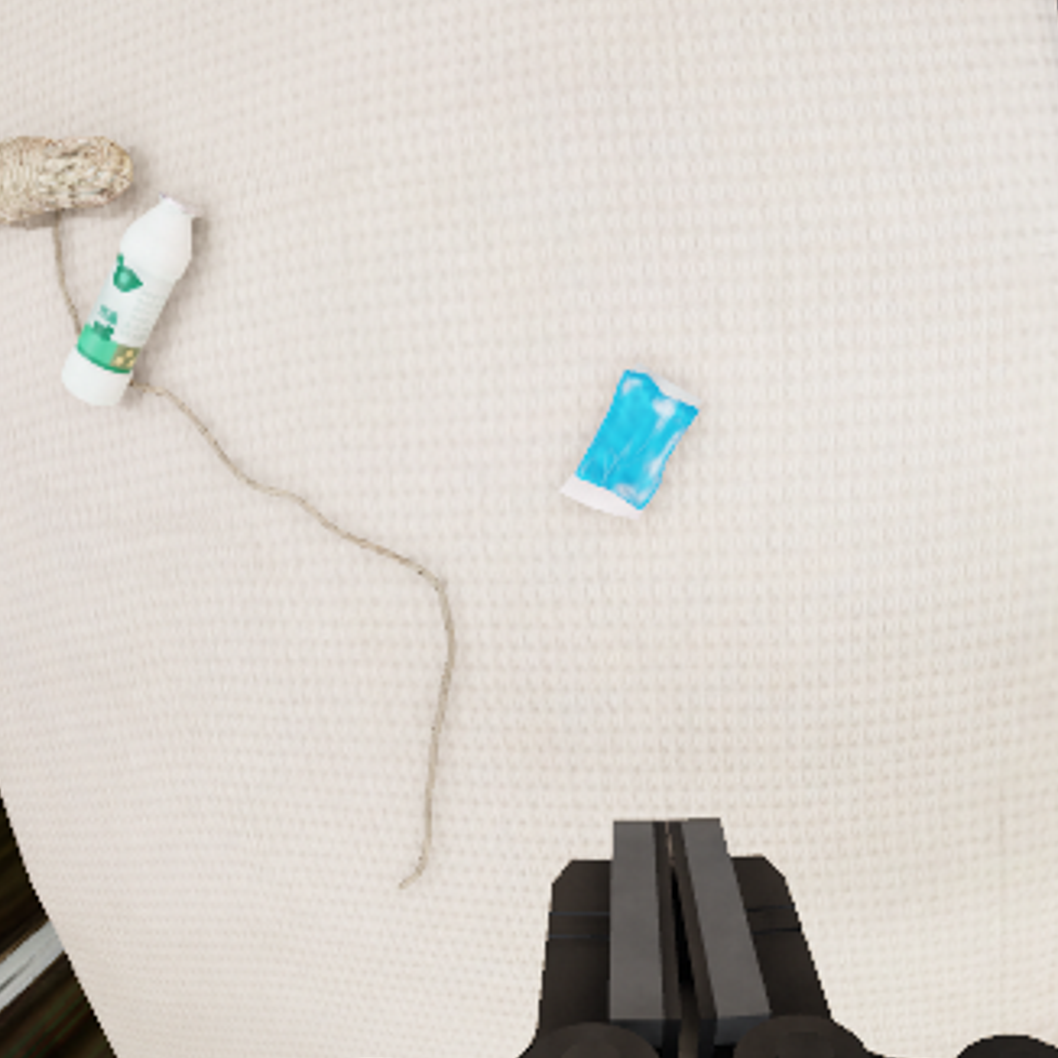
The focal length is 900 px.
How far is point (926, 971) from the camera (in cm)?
43.6
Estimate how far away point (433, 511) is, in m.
0.43
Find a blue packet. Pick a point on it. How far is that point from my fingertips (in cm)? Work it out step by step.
Where the fingertips would meet: at (666, 906), depth ≈ 10.2 cm
Blue packet: at (657, 420), depth ≈ 39.7 cm
Ahead = object depth - fingertip depth = 39.7 - 10.2 = 29.5 cm
Right of the fingertips ≈ 1.8 cm
Down from the fingertips ≈ -7.4 cm
Distance = sqrt(ahead^2 + right^2 + down^2) = sqrt(29.5^2 + 1.8^2 + (-7.4)^2) = 30.5 cm
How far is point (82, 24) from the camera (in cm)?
41.8
